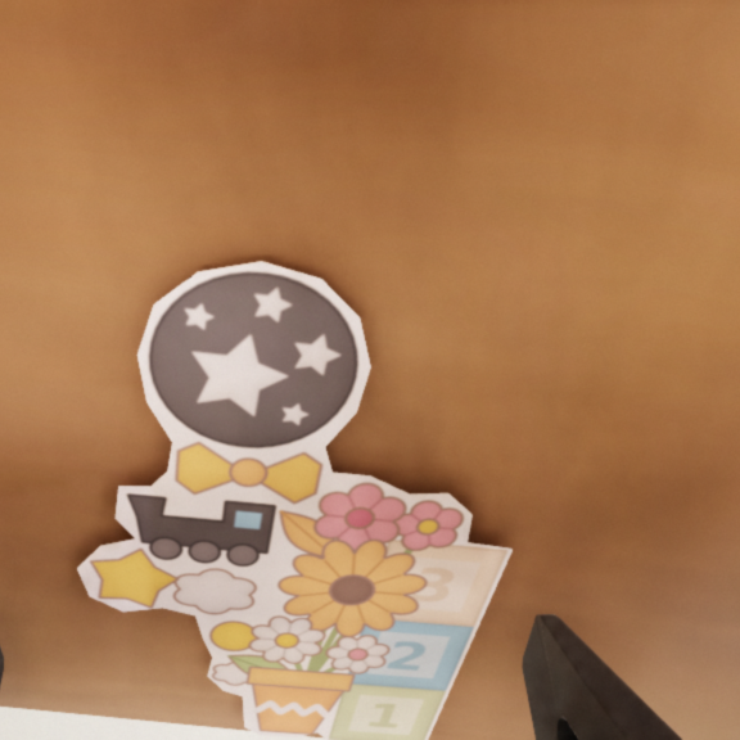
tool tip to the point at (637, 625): 72 millimeters
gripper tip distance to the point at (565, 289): 73 millimeters
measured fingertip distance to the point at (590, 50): 97 millimeters
